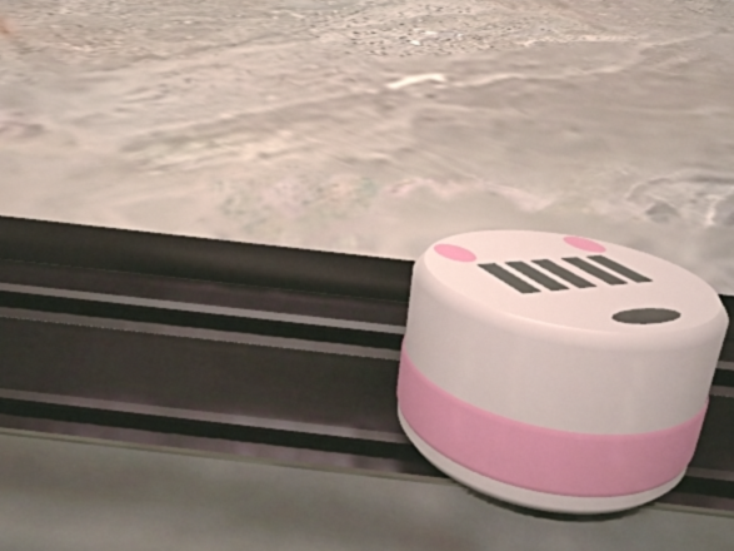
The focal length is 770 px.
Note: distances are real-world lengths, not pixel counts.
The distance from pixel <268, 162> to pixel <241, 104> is 36 millimeters.
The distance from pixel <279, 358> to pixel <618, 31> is 222 millimeters.
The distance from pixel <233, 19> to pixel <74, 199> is 134 millimeters.
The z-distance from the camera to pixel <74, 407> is 137 millimeters.
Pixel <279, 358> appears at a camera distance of 148 millimeters.
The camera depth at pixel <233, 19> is 286 millimeters.
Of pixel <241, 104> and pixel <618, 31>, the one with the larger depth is pixel <618, 31>.
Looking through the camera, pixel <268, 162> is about 197 millimeters away.
